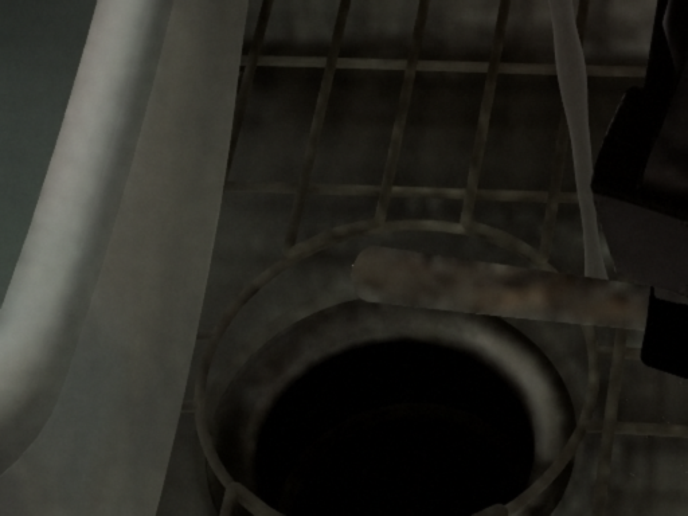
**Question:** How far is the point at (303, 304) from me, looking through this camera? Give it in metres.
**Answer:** Approximately 0.835 m.

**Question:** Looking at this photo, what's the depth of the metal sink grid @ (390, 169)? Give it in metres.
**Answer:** I'd estimate 0.827 m.

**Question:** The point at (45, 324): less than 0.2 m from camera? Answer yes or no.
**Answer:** no

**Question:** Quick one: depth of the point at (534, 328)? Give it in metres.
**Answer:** Looks like 0.817 m.

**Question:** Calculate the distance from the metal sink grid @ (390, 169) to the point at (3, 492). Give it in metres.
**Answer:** Roughly 0.258 m in a straight line.

